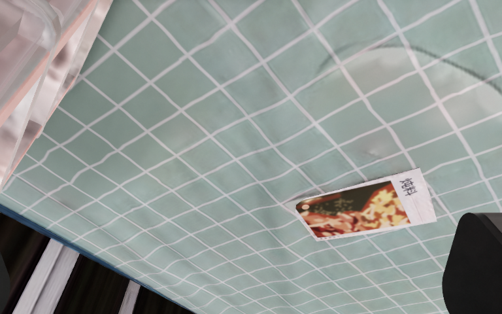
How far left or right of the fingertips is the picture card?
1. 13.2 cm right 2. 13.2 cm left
1
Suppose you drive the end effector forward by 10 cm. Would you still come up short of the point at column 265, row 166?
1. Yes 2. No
1
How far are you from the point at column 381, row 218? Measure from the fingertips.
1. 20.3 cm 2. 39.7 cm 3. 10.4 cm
2
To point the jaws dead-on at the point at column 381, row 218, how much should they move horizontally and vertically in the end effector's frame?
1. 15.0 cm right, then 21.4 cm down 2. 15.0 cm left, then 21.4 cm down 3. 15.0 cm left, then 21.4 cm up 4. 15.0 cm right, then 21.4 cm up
1
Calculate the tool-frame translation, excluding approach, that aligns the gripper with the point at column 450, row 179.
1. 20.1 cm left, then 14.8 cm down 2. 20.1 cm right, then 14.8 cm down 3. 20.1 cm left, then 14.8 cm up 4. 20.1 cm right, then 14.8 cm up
2
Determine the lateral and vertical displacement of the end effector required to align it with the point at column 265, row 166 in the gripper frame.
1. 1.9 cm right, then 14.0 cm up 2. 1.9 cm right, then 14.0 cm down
2
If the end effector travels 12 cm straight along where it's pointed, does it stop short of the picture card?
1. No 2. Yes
2
